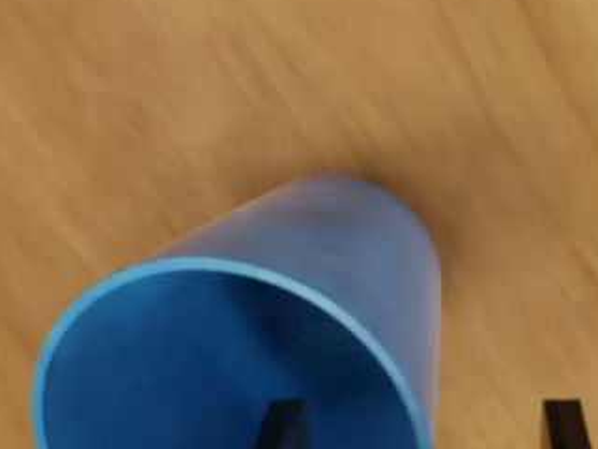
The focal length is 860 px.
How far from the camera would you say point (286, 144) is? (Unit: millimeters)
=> 231 millimeters
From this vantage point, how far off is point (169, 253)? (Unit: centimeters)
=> 15.9 centimeters
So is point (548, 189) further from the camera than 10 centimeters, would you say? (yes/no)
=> Yes
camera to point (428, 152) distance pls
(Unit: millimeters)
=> 220 millimeters
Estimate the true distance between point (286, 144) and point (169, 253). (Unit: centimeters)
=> 8.0 centimeters
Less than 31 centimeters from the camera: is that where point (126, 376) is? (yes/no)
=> Yes
